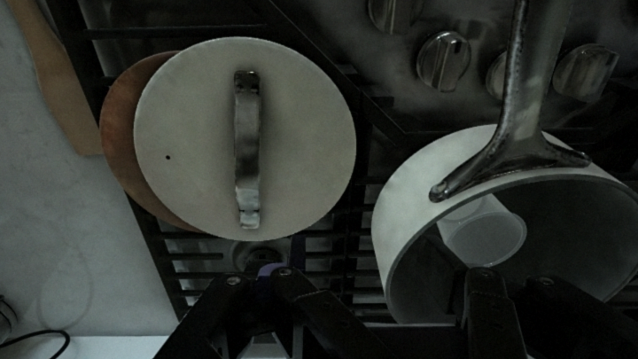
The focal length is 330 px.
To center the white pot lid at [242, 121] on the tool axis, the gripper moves 3.1 inches left and 2.0 inches up.
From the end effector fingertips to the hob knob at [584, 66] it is 11.3 inches.
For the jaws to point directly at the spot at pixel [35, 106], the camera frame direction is up.
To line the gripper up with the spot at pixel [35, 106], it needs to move 12.0 inches left.
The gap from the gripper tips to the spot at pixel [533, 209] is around 11.3 inches.
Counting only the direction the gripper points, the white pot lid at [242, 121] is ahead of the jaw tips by 5.0 inches.
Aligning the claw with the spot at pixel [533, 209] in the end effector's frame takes 8.6 inches right and 1.7 inches down.
